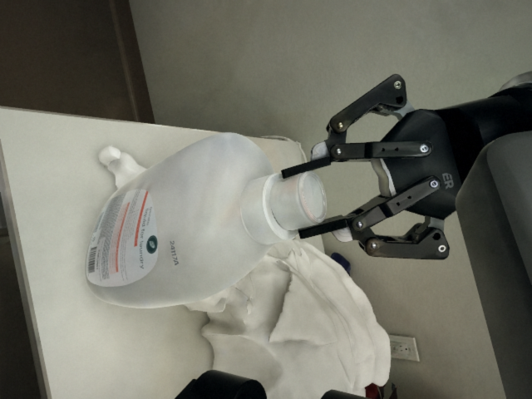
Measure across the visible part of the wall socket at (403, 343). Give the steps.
Actual size: about 7.2 cm
Edges: (402, 359), (405, 335)
Size in pixels = sqrt((405 - 402)^2 + (359 - 335)^2) = 24 px
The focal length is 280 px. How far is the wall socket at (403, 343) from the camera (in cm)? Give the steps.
Distance = focal length * actual size / size in pixels = 280 * 7.2 / 24 = 84.0 cm
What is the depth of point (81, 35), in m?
1.35
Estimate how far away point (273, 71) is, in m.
0.97
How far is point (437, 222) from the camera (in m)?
0.21
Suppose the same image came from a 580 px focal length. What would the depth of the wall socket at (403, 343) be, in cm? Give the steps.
Distance = focal length * actual size / size in pixels = 580 * 7.2 / 24 = 174.0 cm
